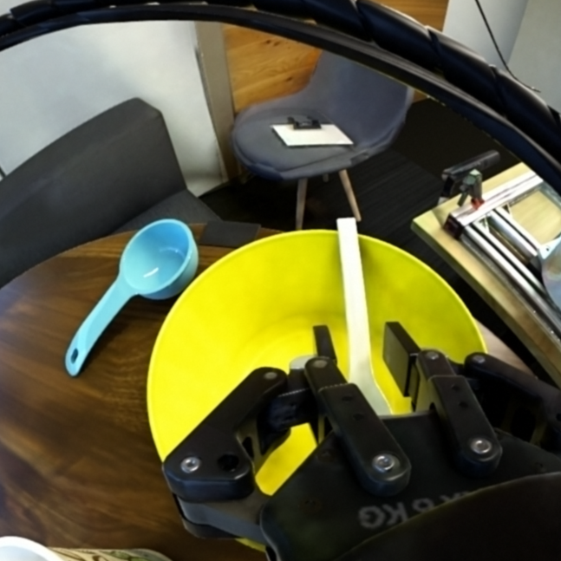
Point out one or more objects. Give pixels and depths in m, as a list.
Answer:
- light blue measuring cup [156,248]: 0.279 m
- spoon [354,286]: 0.194 m

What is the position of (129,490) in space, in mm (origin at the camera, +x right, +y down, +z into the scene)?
(-103, 134, 186)

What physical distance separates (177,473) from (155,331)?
0.194 metres

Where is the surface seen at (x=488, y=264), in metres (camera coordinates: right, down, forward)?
(0.349, -0.038, 0.518)

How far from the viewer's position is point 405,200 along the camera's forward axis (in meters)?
1.817

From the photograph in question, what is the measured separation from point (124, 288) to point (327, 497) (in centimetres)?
22.0

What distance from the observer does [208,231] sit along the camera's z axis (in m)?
0.301

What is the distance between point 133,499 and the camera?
183mm

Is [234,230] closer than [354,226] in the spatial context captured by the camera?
No

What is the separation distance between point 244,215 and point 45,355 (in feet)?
5.206

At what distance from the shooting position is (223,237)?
0.296 metres

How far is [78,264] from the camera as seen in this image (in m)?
0.301

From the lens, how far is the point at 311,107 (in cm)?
155.4

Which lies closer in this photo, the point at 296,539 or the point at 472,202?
the point at 296,539

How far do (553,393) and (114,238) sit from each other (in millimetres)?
348

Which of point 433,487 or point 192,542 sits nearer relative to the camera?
point 433,487

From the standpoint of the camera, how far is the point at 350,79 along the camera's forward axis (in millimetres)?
1478

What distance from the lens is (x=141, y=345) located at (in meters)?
0.246
